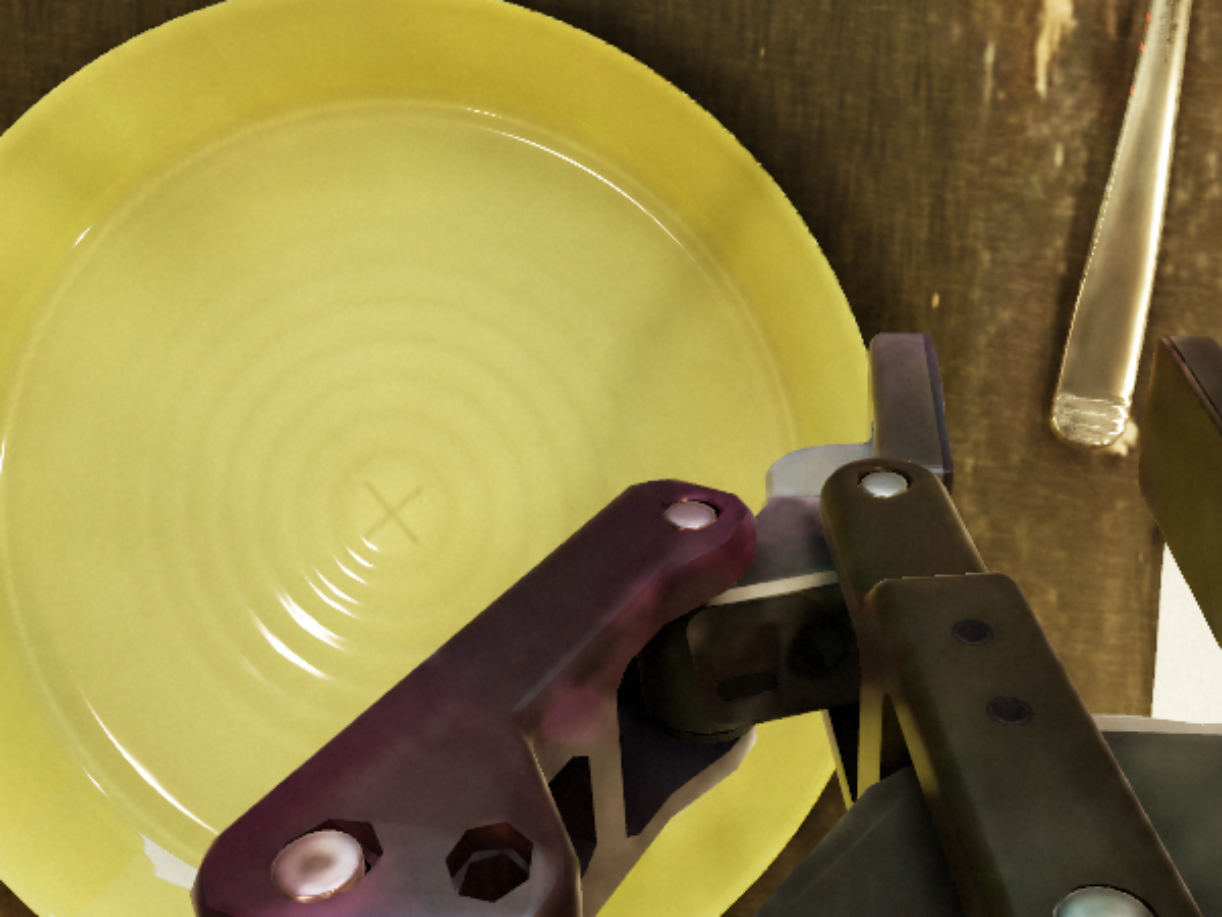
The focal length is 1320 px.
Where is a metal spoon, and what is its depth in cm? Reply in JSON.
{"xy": [1094, 320], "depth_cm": 23.7}
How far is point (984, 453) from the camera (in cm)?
24.4
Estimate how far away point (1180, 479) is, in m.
0.15
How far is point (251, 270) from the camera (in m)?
0.25
